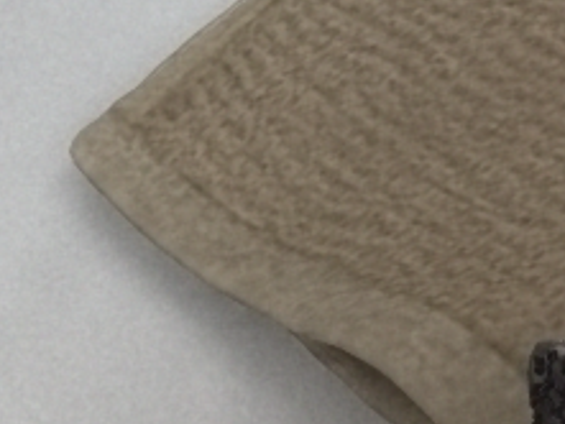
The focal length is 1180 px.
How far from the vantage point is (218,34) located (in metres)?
0.316

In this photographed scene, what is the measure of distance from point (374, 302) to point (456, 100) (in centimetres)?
6.3

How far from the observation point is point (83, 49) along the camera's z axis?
0.342 metres

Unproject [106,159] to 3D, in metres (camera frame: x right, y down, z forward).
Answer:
(-0.045, -0.013, 0.300)

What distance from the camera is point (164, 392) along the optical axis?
274 mm

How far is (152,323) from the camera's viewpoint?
0.936 feet

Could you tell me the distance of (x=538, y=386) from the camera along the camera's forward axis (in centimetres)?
14.9

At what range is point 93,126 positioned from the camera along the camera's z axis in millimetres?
306

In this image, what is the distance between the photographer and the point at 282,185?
0.285m

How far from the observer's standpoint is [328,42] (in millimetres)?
306

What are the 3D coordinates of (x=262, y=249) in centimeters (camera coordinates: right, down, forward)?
(-0.5, 0.9, 27.6)

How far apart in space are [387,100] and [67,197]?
0.089 metres

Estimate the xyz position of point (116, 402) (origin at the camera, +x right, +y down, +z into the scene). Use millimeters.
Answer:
(-39, 45, 276)

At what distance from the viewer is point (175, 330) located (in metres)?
0.283
